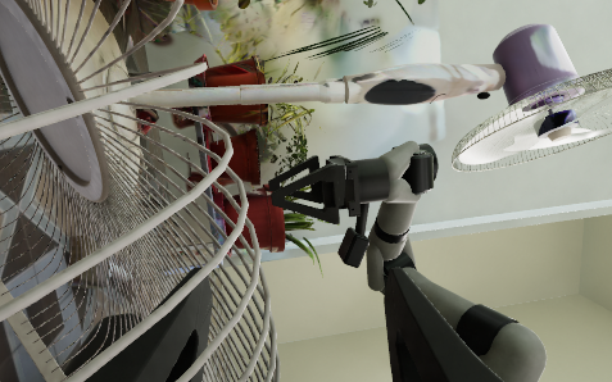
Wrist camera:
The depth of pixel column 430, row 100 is 79.5 centimeters.
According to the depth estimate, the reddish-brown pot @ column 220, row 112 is 100.0 centimeters from the camera.
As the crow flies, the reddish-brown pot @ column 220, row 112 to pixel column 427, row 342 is 99.1 centimeters.
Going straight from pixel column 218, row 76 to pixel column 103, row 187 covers 84.2 centimeters.
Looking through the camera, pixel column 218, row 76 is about 98.0 centimeters away.
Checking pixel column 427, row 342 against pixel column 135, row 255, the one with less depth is pixel column 427, row 342.
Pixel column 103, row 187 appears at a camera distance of 20.0 centimeters.
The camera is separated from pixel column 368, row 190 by 46.6 centimeters.
